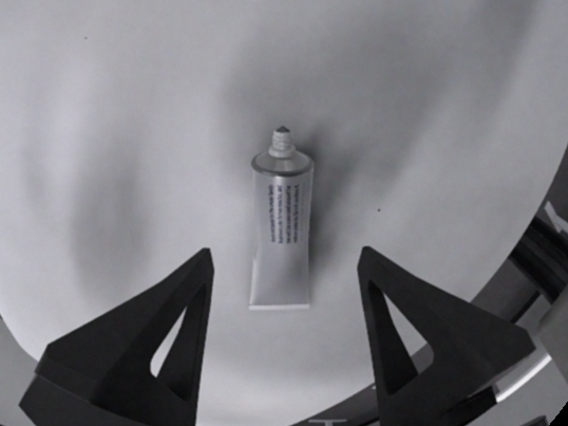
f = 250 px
Prompt: Lateral offset direction of pixel 190,114 relative to the TCP: left or right?
Response: For pixel 190,114, it's left.

Prompt: The gripper must shift which way to line up with pixel 39,211, left or right?
Response: Easy: left.

Prompt: Does the silver toothpaste tube at pixel 283,266 lie closer than 0.1 m to the tips of the claw? (Y/N)
Response: Y

Prompt: Is pixel 190,114 still farther away than 0.14 m along the line the tool tip is pointing? (Y/N)
Response: N

Prompt: Forward gap along the tool axis between gripper tips and pixel 39,211?
Response: About 0.064 m, forward only.

